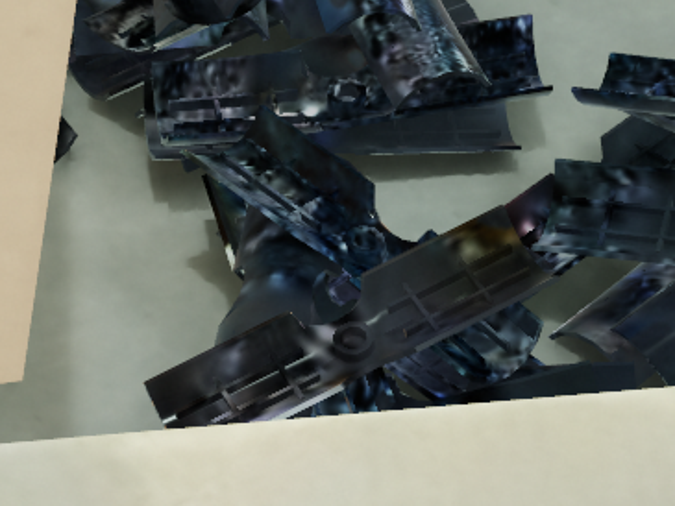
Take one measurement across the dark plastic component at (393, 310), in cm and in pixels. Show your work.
Real size ≈ 11.8 cm
Opposite edges: (163, 425), (524, 246)
Apparent size = √((524 - 163)² + (425 - 246)²) = 403 px
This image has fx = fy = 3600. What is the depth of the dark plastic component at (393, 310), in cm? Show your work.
Depth = focal length · real size / apparent size = 3600 · 11.8 / 403 = 105.4 cm
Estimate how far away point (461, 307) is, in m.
1.03
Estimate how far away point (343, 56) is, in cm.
117.8
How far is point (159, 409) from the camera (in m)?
1.02
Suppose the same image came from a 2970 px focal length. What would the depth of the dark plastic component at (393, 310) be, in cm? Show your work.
Depth = focal length · real size / apparent size = 2970 · 11.8 / 403 = 87.0 cm
